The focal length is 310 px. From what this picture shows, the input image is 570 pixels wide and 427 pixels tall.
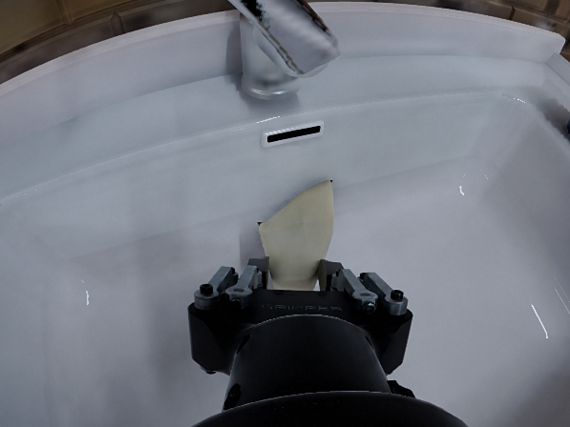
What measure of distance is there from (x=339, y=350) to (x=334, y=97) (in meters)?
0.209

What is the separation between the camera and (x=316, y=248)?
221 mm

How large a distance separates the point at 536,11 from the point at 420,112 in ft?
1.153

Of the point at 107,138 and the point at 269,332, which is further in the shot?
the point at 107,138

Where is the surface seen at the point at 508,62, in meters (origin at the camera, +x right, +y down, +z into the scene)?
(0.310, -0.209, 0.318)

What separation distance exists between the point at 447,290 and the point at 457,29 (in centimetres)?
29.2

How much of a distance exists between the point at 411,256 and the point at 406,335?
22.1 centimetres

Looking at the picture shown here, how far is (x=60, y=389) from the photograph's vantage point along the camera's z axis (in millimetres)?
194

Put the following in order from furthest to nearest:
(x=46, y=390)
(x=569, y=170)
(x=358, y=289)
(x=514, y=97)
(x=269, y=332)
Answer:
(x=514, y=97) → (x=569, y=170) → (x=46, y=390) → (x=358, y=289) → (x=269, y=332)

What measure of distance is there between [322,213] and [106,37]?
242mm

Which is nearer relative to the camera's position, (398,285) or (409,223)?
(398,285)

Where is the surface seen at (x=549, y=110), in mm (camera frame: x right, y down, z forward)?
(314, -122, 261)

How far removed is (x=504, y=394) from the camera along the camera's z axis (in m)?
0.222

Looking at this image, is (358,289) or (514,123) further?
(514,123)

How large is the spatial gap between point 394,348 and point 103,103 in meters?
0.277

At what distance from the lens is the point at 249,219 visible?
0.291 m

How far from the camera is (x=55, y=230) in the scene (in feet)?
0.719

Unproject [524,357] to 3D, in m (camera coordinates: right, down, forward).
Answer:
(0.260, 0.158, 0.242)

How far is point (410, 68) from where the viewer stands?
273 millimetres

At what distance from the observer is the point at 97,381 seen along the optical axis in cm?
22.6

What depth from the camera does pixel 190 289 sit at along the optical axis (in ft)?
0.952

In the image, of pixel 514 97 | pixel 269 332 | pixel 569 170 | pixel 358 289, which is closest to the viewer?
pixel 269 332

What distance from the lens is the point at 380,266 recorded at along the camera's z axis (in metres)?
0.311
